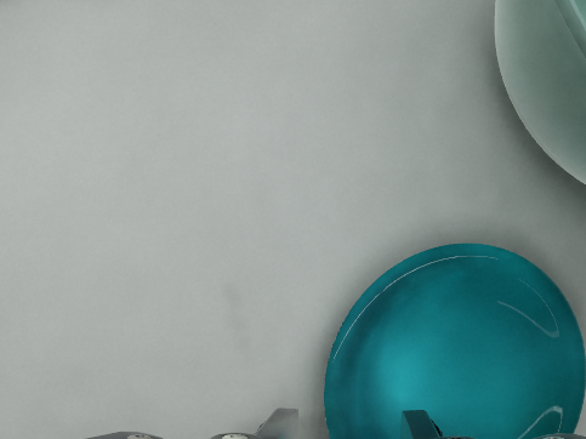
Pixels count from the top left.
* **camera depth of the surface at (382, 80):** 0.171 m
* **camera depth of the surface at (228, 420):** 0.149 m
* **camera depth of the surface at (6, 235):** 0.151 m
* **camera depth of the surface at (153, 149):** 0.160 m
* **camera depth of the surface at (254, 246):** 0.158 m
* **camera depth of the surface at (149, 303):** 0.152 m
